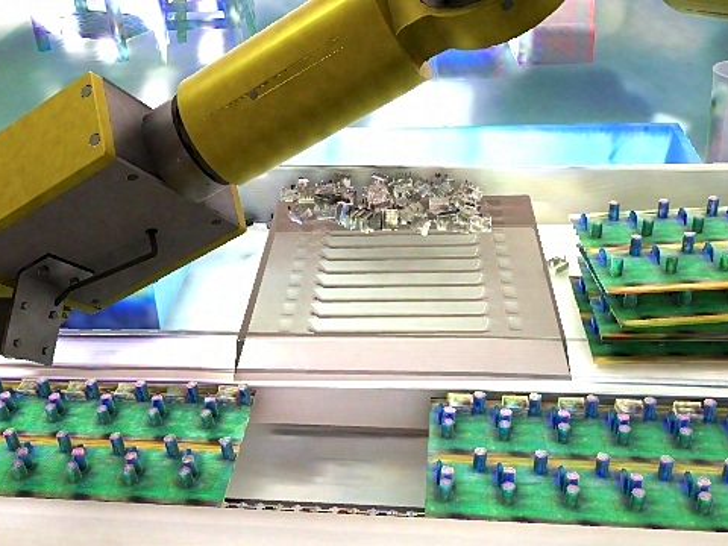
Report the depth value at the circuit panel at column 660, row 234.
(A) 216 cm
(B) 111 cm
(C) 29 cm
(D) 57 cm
D
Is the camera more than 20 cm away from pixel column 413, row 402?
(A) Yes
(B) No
A
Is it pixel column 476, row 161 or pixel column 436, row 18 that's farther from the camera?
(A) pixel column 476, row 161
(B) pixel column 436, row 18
A
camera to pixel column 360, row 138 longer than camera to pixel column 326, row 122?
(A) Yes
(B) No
A
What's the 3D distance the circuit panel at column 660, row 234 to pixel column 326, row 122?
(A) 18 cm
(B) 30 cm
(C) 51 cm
B
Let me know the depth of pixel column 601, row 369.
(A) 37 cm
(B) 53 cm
B
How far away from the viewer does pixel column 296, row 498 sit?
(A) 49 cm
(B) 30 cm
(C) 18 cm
A
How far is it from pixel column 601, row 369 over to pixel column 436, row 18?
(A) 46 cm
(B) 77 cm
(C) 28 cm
C
